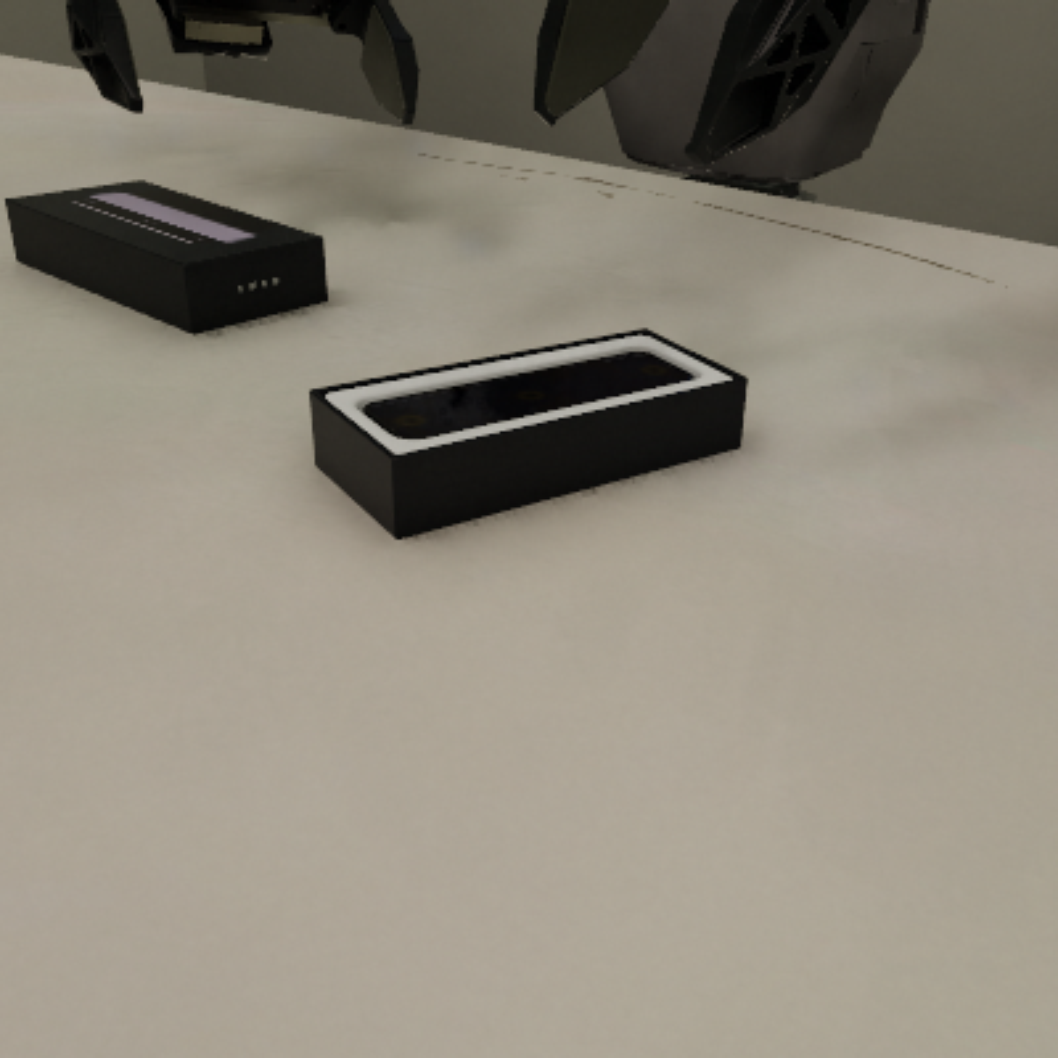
What is the real-world size of the black box at (458, 485) at its longest (millimetres)? Number only. Answer: 111
The black box lid and the black box at (458, 485): which is further from the camera? Answer: black box lid
